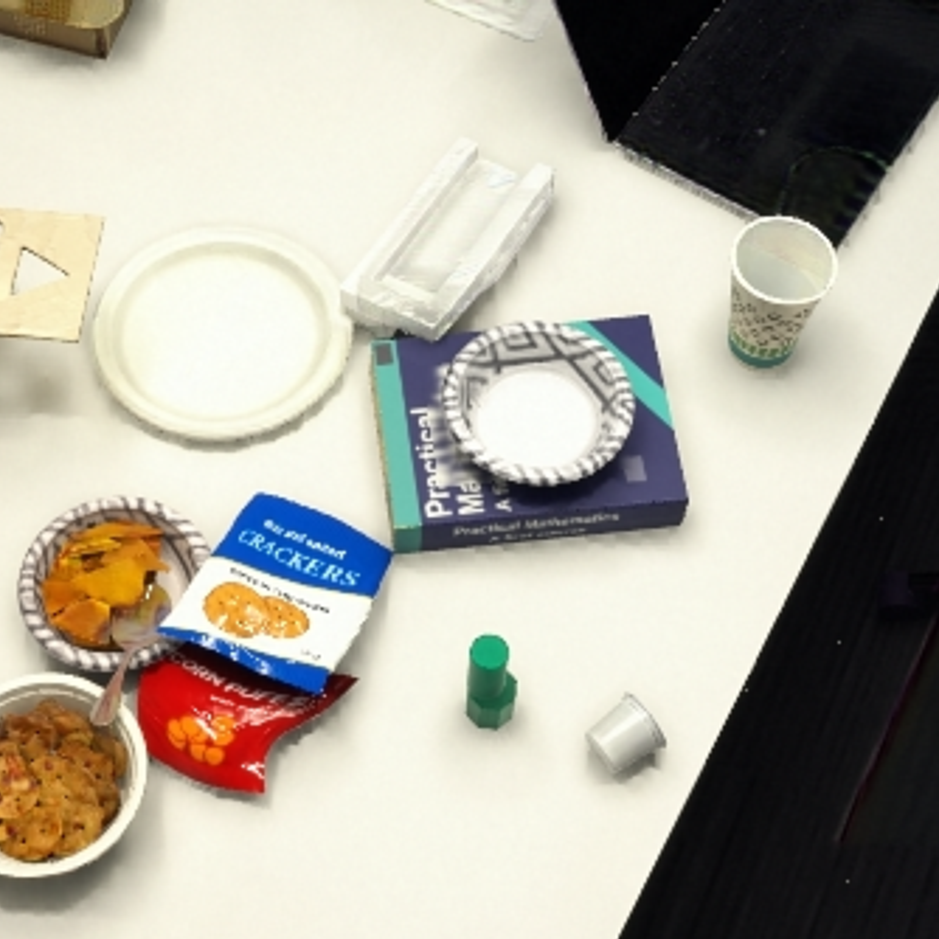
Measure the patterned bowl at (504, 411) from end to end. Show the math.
Real size ≈ 15.2 cm
Endpoints: (441, 402), (631, 402)
Size in the image = 631 - 441 = 190 px
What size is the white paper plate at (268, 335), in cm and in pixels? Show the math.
Real size ≈ 22.2 cm
Endpoints: (90, 333), (350, 333)
Size in the image = 350 - 90 = 260 px
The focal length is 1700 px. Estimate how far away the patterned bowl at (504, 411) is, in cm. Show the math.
Depth = focal length * real size / size in the image = 1700 * 15.2 / 190 = 136.0 cm
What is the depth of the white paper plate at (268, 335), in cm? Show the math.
Depth = focal length * real size / size in the image = 1700 * 22.2 / 260 = 145.2 cm
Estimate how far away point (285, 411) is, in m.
1.418
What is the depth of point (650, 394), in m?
1.401
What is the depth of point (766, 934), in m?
1.993
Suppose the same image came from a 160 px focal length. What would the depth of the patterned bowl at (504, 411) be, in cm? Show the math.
Depth = focal length * real size / size in the image = 160 * 15.2 / 190 = 12.8 cm
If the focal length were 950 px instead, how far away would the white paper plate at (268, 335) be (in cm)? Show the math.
Depth = focal length * real size / size in the image = 950 * 22.2 / 260 = 81.1 cm
